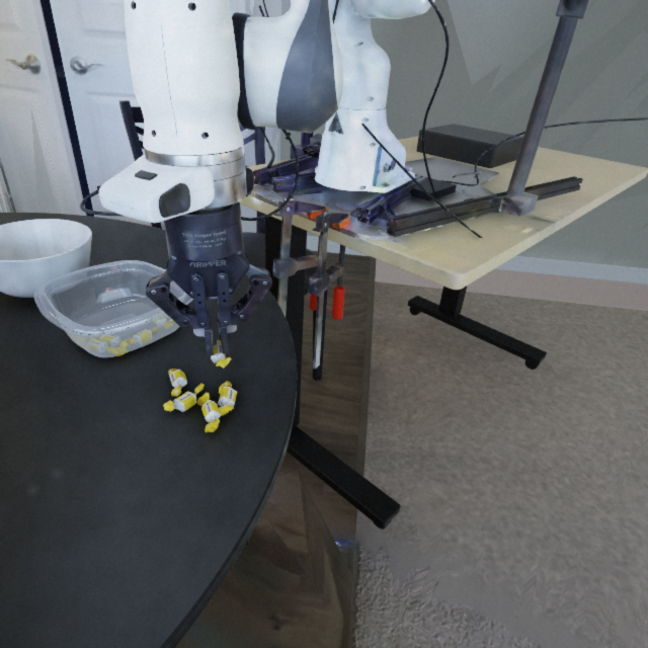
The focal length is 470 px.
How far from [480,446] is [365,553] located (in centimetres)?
55.9

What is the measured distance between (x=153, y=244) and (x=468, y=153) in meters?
0.921

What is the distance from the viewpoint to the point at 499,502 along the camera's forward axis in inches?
52.14

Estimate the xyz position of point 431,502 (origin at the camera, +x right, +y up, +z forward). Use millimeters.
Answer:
(302, -501, 1310)

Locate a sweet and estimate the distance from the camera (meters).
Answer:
[210, 406], 0.488 meters

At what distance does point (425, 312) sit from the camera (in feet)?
6.648

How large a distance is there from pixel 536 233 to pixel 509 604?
84.5cm

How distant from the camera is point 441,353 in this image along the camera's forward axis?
195.3 centimetres

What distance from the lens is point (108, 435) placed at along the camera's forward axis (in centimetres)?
46.8

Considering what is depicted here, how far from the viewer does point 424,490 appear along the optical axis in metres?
1.344

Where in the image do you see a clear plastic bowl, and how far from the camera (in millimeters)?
(100, 303), 669 millimeters

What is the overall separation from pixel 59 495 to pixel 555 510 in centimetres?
131.8

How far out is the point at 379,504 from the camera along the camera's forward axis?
3.834ft

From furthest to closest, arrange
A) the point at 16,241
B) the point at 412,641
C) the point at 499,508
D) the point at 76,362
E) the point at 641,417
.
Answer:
the point at 641,417
the point at 499,508
the point at 412,641
the point at 16,241
the point at 76,362

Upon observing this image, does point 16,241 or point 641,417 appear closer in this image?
point 16,241

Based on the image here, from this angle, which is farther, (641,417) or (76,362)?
(641,417)

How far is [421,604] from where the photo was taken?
1068mm

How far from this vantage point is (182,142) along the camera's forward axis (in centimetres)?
38.3

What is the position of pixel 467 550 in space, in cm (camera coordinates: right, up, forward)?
(36.6, -57.8, 119.2)
